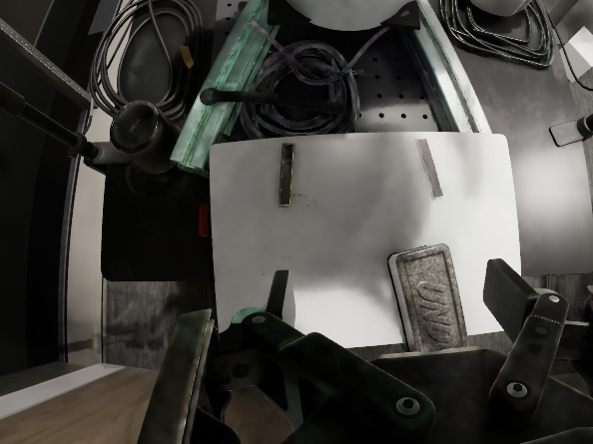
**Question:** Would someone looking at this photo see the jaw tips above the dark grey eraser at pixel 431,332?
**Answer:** Yes.

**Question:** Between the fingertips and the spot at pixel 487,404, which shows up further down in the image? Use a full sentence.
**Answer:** The spot at pixel 487,404 is further down in the image.

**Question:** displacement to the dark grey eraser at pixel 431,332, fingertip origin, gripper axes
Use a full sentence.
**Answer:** To land the fingertips on the dark grey eraser, translate the gripper 0.066 m to the right, 0.107 m down and 0.103 m forward.

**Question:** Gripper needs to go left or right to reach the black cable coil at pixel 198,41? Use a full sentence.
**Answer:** To line up with the black cable coil at pixel 198,41, the gripper must shift left.

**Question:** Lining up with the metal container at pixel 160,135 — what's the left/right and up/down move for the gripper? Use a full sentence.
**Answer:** To aim the arm at the metal container, jog it 0.190 m to the left and 0.052 m up.

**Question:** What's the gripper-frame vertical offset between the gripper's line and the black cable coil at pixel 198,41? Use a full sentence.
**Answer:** Relative to where the jaws point in the wrist view, the black cable coil at pixel 198,41 is 0.164 m up.

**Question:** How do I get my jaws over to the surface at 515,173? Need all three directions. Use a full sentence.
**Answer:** For the tool tip to get to the surface at 515,173, move it 0.205 m to the right, 0.011 m up and 0.254 m forward.

